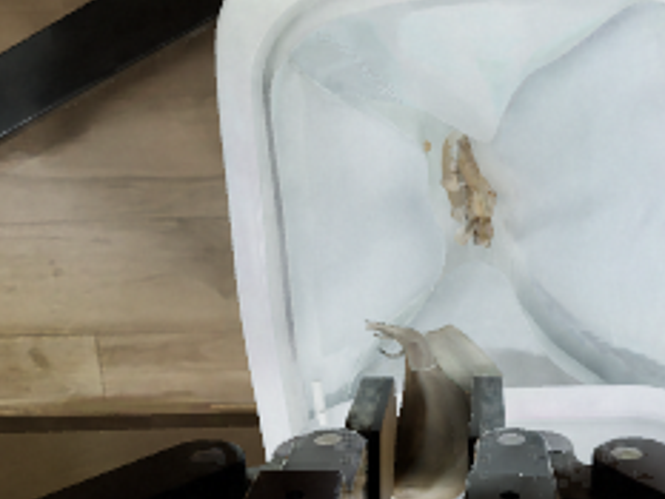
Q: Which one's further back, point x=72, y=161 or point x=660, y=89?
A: Measured from the camera, the farther of point x=72, y=161 and point x=660, y=89 is point x=72, y=161.
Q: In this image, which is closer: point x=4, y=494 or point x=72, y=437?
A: Weighing point x=4, y=494 against point x=72, y=437 for camera distance, the nearer is point x=4, y=494.
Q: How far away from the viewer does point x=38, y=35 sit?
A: Point x=38, y=35 sits 100.2 cm from the camera.
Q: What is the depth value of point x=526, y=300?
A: Point x=526, y=300 has a depth from the camera of 75.3 cm.
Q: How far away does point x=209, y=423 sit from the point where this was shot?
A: The picture puts point x=209, y=423 at a depth of 112.4 cm.
